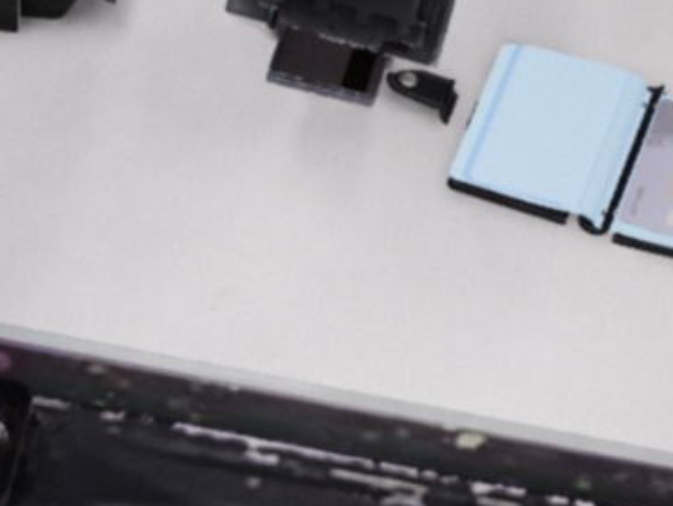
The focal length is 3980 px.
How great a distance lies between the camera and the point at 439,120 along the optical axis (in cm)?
202.4

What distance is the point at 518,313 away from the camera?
1952mm

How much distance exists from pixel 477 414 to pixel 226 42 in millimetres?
259

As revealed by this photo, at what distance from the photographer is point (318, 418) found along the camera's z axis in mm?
1919

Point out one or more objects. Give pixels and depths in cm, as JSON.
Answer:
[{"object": "gift card", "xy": [672, 127], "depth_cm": 202.6}]

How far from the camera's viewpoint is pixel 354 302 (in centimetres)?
194.8

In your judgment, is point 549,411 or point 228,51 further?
point 228,51

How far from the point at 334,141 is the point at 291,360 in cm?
14.0

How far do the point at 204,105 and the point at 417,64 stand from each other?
0.175m

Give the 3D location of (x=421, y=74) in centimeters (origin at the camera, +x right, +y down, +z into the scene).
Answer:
(4.3, -9.0, 202.7)

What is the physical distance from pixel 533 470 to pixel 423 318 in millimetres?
96

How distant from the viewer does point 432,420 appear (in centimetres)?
192.3

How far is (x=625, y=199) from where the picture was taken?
1.995 m

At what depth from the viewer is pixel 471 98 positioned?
2035mm

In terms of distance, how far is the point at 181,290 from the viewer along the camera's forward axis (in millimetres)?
1944

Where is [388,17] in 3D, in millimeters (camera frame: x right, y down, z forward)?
(24, -110, 1857)

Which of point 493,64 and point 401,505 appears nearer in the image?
point 401,505
